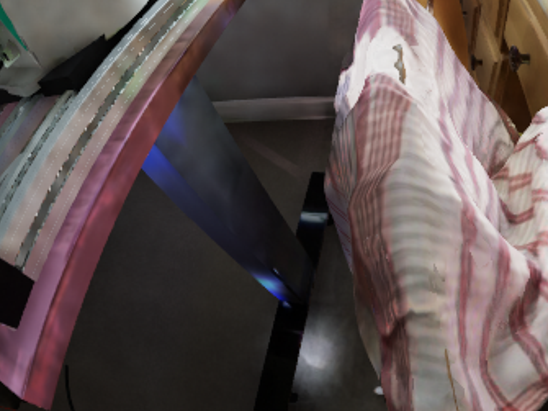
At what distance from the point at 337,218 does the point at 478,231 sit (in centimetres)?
15.1

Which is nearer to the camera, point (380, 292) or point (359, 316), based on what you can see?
point (380, 292)

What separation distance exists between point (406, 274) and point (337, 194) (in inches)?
5.19

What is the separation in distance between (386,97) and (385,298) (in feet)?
0.266

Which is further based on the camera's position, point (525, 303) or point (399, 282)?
point (525, 303)

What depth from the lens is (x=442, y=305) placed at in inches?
4.39

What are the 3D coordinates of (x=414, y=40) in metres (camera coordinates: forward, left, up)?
(0.162, -0.068, 0.083)

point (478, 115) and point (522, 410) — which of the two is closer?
point (522, 410)

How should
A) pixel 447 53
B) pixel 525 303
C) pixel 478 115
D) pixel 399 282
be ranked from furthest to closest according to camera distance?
pixel 478 115 → pixel 447 53 → pixel 525 303 → pixel 399 282

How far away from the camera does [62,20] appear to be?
235 millimetres

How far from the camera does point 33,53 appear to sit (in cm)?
24.0

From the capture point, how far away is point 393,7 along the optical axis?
0.558ft

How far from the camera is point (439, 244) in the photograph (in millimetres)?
117

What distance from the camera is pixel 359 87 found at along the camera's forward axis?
20.2 centimetres

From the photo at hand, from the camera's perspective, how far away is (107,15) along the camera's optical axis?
254 mm

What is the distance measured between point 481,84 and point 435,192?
58.1 centimetres

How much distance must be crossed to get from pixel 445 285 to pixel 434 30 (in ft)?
0.507

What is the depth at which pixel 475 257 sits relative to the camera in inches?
4.96

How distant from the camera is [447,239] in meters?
0.120

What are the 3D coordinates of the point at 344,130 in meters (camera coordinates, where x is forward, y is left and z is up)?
(0.193, -0.037, 0.040)

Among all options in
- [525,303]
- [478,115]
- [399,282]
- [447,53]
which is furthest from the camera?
[478,115]

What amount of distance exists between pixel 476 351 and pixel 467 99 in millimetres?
170

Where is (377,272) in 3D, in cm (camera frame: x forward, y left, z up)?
(13.0, -3.7, -2.5)
